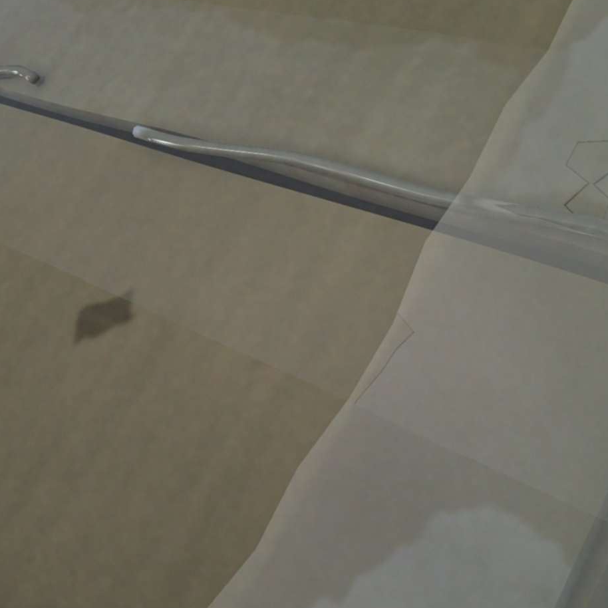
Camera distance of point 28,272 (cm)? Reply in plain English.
Point 28,272 has a depth from the camera of 14.0 centimetres.

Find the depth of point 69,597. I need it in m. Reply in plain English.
In camera coordinates, point 69,597 has a depth of 0.109 metres.

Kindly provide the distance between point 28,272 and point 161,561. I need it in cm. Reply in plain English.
A string stretched from point 28,272 to point 161,561 would measure 5.2 centimetres.

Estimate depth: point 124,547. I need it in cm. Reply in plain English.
Relative to the camera, point 124,547 sits at a depth of 10.8 centimetres.

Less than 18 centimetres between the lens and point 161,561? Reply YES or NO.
YES.

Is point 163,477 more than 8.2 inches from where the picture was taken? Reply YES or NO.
NO.

